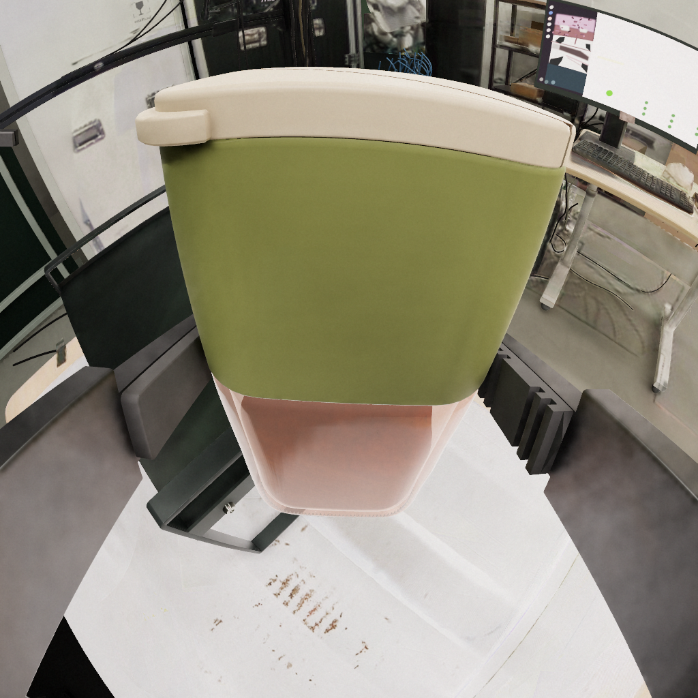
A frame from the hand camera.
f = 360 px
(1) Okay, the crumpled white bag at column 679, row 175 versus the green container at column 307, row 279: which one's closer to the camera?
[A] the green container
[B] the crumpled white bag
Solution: A
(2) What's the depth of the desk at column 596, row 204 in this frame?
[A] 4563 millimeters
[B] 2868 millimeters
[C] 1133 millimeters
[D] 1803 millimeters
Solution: C
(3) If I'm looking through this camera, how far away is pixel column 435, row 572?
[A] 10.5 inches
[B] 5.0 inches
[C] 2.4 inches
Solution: A
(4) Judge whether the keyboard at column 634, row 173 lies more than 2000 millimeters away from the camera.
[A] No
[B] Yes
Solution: A
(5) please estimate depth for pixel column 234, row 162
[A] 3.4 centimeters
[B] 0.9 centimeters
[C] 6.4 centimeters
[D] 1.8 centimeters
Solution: A
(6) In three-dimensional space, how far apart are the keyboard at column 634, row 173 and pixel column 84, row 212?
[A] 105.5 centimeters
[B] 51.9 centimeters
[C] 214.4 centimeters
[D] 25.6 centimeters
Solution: C
